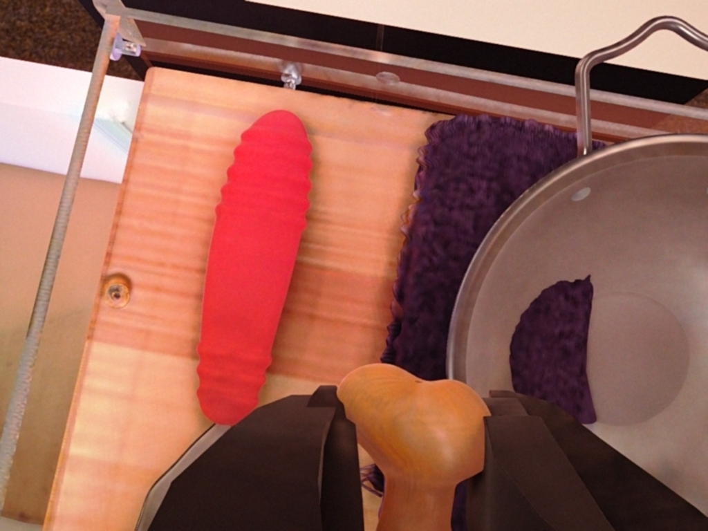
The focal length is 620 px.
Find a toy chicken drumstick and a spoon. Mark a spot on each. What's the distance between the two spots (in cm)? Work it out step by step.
Toy chicken drumstick: pixel (414, 438), depth ≈ 7.4 cm
Spoon: pixel (234, 375), depth ≈ 15.0 cm
Offset across the image ≈ 3.7 cm
Depth offset = 15.0 − 7.4 = 7.6 cm
Distance = √(offset across the image² + depth offset²) = √(3.7² + 7.6²) = 8.5 cm
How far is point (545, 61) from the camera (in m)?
0.35
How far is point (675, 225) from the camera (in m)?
0.15
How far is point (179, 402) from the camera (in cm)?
16.1
